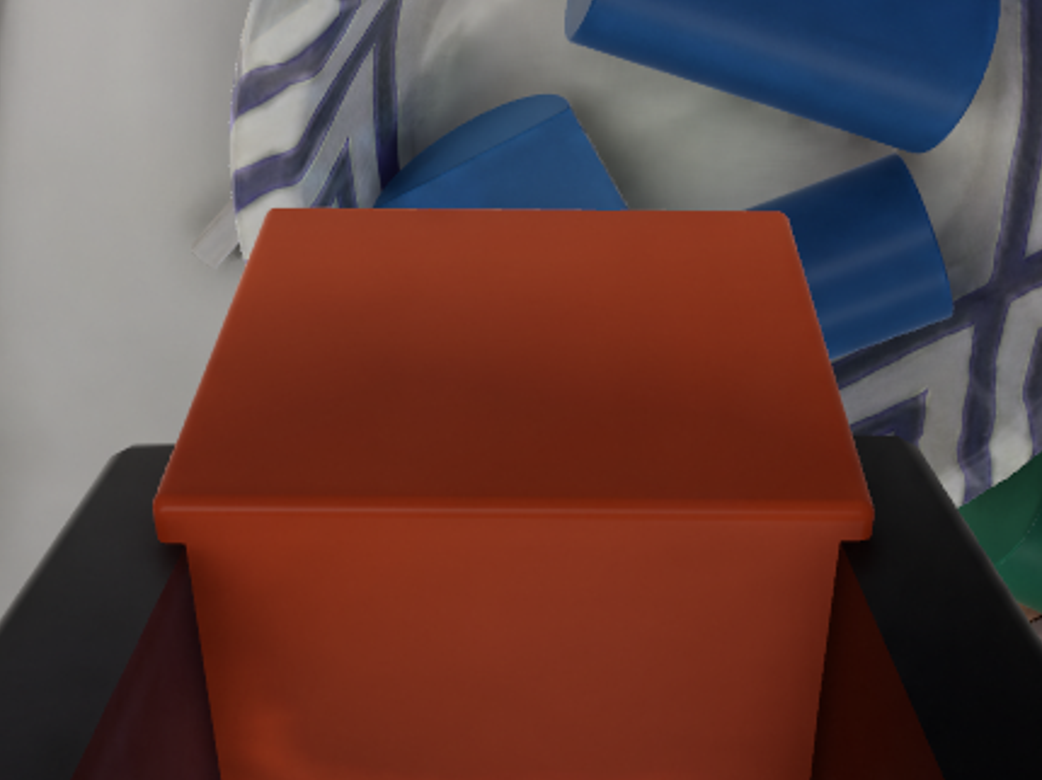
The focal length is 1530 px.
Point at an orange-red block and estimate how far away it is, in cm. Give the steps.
Position in the image: (585, 483)
Opposite edges: (191, 585), (833, 592)
Apparent span = sqrt((833 - 191)^2 + (592 - 585)^2) = 642 px
Physical span: about 2.7 cm
Depth = focal length * physical span / apparent span = 1530 * 2.7 / 642 = 6.4 cm
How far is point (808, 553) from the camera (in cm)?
6.2
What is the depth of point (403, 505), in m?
0.06
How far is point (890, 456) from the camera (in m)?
0.07
